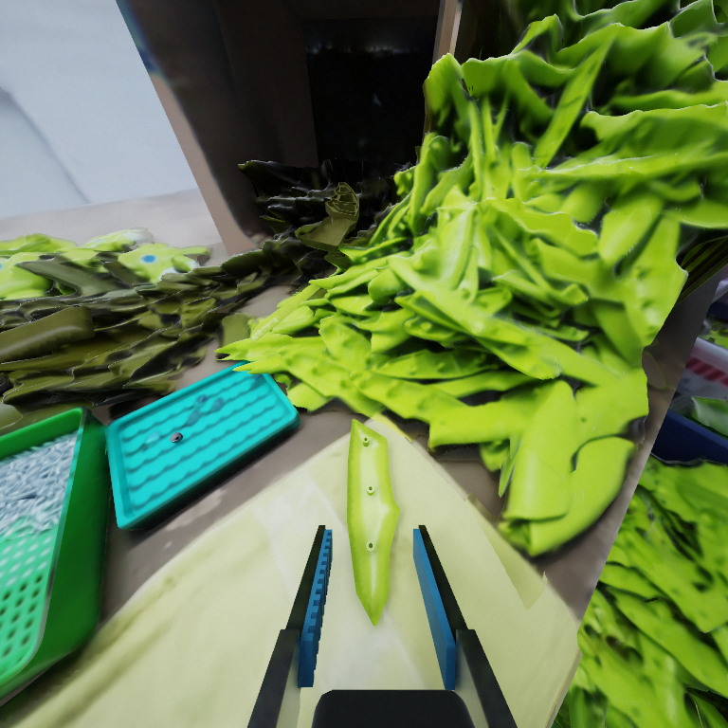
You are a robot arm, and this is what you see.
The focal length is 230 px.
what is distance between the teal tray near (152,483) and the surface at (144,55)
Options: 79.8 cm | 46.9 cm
46.9 cm
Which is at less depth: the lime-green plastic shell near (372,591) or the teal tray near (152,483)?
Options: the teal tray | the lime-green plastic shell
the lime-green plastic shell
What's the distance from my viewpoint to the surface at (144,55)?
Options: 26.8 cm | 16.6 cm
26.8 cm
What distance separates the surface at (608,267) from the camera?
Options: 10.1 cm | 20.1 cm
20.1 cm
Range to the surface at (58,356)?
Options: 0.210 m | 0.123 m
0.210 m
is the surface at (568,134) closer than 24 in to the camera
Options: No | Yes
Yes
